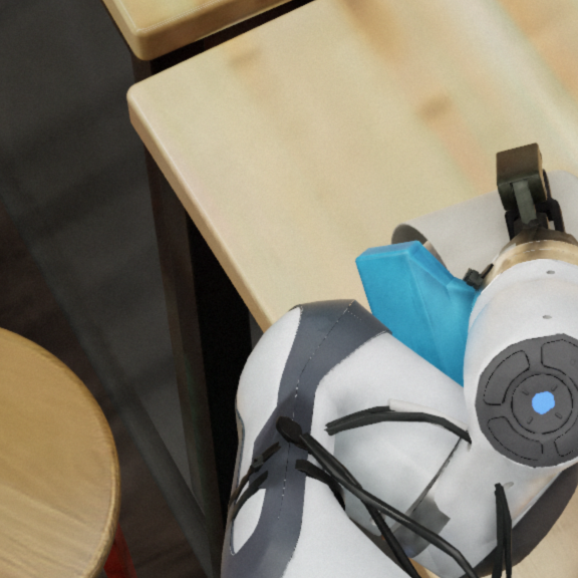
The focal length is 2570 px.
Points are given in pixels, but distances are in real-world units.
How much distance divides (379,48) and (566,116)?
0.154 m

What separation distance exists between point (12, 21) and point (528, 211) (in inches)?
67.64

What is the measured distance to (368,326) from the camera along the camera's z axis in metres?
1.399

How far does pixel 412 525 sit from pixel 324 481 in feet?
0.174

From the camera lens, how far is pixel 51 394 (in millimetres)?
2183

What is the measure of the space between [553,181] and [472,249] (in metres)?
0.083

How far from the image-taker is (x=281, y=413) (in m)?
1.335

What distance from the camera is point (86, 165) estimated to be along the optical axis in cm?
307.2

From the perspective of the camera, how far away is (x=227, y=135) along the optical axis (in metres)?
1.937

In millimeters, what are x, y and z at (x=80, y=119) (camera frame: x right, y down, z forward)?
(-250, -203, 3104)

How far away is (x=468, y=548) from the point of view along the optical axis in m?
1.392

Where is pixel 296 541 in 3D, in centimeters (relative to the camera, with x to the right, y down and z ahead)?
(0.4, 12.2, 124.0)

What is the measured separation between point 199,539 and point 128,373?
22.5 cm

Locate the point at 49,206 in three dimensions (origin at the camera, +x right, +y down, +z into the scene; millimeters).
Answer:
(-283, -98, 3045)

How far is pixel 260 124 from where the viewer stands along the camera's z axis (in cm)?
194.1

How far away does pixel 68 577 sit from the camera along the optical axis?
209.9 cm

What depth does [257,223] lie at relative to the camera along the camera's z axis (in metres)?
1.897
